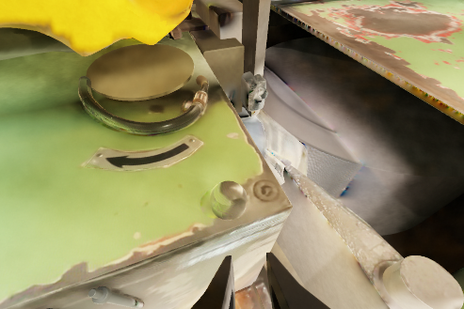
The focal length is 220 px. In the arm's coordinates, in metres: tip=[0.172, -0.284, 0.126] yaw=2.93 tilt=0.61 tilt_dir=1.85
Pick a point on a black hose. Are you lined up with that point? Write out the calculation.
Black hose: at (110, 121)
Spot straight below the gripper: (231, 218)
Gap right in the picture ≈ -0.057 m
Gap up in the picture ≈ 0.017 m
Picture right, in the arm's axes = (cos(yaw), sin(yaw)) = (cos(2.93), sin(2.93)) = (-0.978, 0.210)
Picture up, in the arm's axes = (-sin(yaw), cos(yaw)) = (-0.210, -0.978)
Move = gap right × picture right + gap up × picture up = -0.057 × (-0.978, 0.210) + 0.017 × (-0.210, -0.978) = (0.052, -0.029) m
Target = tip + move = (0.172, -0.284) + (0.052, -0.029) = (0.224, -0.313) m
Length of the move = √(0.052² + (-0.029)²) = 0.060 m
Lined up (within 0.02 m)? 0.060 ≥ 0.02, so no
